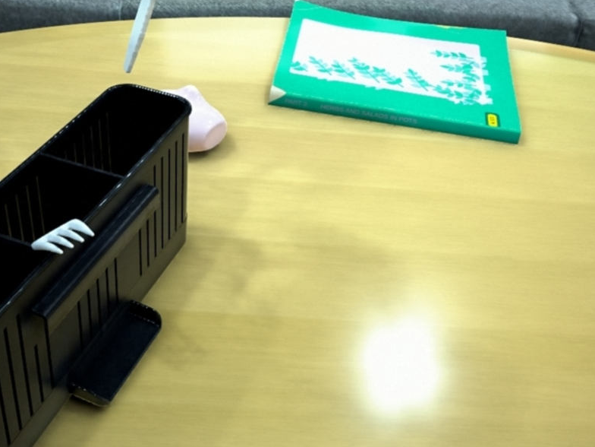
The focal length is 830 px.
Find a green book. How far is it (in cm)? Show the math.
Position in the image: (389, 71)
Edges: (281, 51), (513, 87)
Span in pixels = √((513 - 281)² + (87 - 51)²) = 235 px
Real span ≈ 22.9 cm
Distance from the camera = focal length · real span / span in pixels = 830 · 22.9 / 235 = 80.9 cm
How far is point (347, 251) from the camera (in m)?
0.611
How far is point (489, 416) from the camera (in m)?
0.503
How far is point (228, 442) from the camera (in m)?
0.469
